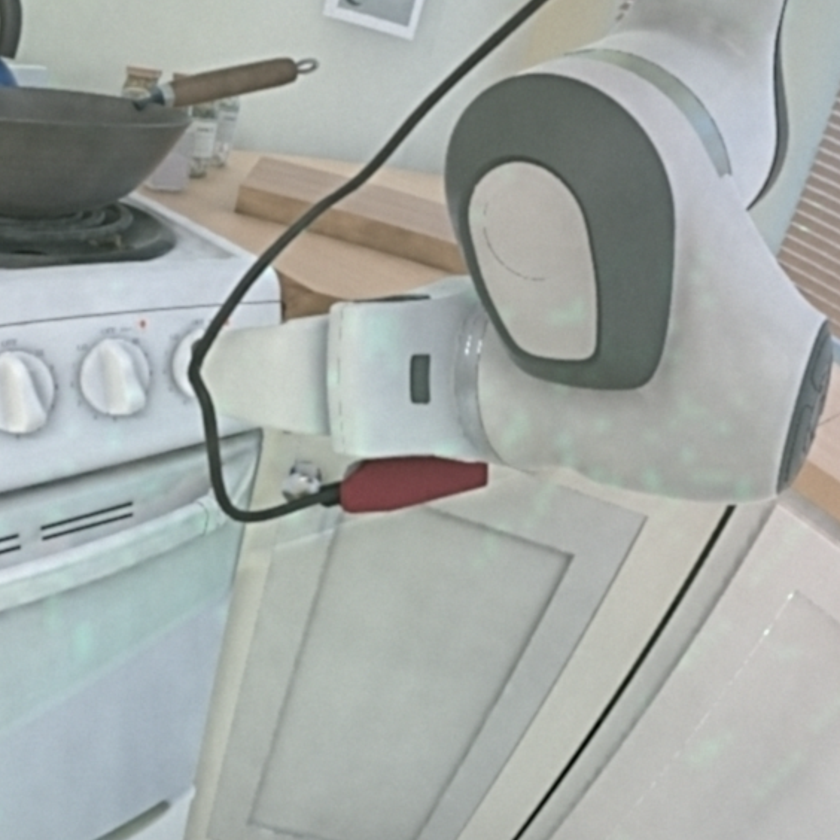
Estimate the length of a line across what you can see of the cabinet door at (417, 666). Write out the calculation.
Actual span ≈ 32.7 cm
Opposite edges: (254, 626), (543, 698)
Apparent span = √((543 − 254)² + (698 − 626)²) = 298 px
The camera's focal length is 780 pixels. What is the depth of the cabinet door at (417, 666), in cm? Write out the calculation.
Distance from the camera = focal length × actual span ÷ apparent span = 780 × 32.7 ÷ 298 = 85.6 cm
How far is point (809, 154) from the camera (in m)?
0.989
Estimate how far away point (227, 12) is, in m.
0.930
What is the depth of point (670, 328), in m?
0.231
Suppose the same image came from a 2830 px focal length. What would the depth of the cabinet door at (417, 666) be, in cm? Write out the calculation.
Distance from the camera = focal length × actual span ÷ apparent span = 2830 × 32.7 ÷ 298 = 310.5 cm
